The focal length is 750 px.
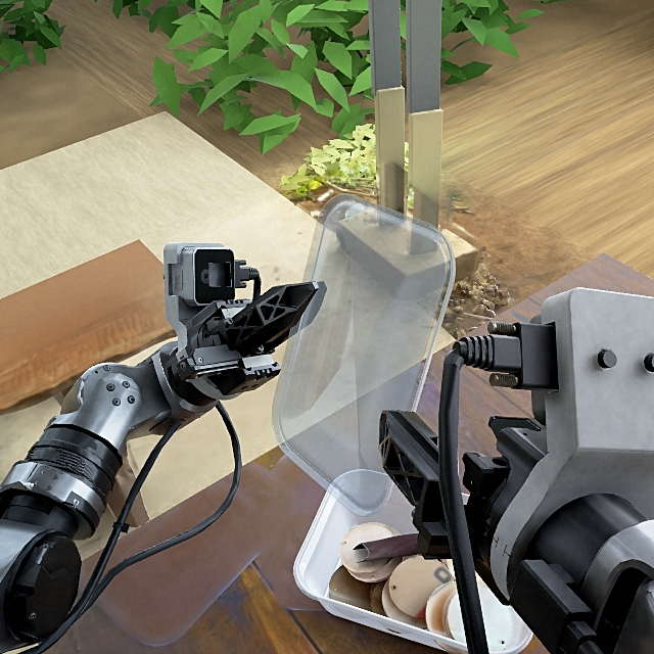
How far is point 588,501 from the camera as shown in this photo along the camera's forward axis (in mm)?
257

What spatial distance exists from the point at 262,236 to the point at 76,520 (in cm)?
186.3

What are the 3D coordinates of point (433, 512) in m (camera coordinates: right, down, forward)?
(0.041, 0.071, 0.288)

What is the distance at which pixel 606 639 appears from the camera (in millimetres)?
237

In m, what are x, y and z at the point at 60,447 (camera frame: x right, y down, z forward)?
(-0.176, 0.079, 0.494)

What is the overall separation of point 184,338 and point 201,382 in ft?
0.111

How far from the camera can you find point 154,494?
1.606 meters

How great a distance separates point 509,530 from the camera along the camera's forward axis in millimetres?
260

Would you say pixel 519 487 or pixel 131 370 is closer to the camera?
pixel 519 487

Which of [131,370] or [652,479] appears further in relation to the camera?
[131,370]

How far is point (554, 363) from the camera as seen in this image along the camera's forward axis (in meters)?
0.256

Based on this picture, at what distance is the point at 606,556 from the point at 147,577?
48.1 cm

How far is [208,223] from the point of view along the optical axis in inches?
93.88

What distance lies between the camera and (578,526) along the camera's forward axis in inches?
9.76

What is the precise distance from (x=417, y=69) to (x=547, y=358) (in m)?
1.573

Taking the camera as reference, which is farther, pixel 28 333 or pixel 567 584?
pixel 28 333

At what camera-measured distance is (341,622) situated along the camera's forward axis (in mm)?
579
